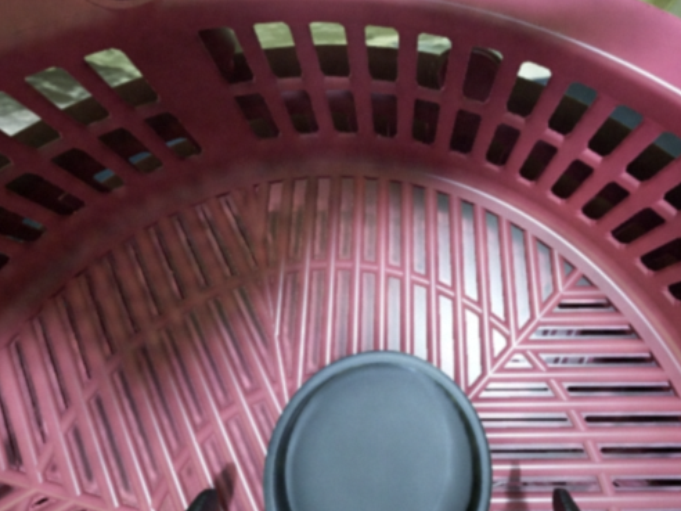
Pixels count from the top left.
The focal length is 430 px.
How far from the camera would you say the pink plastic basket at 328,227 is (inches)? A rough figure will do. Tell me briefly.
The depth is 6 inches.

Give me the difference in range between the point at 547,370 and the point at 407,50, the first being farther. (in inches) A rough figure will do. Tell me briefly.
The point at 547,370 is 1 inch farther back.

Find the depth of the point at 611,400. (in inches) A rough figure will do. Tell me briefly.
Estimated at 5 inches.

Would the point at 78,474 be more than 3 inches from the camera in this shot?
Yes

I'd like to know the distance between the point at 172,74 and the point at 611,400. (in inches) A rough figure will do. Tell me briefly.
Approximately 6 inches.

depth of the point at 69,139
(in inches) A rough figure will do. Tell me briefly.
5 inches from the camera.

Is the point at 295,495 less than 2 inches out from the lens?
No

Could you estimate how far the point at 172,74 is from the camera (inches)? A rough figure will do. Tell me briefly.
The camera is 5 inches from the point at 172,74.

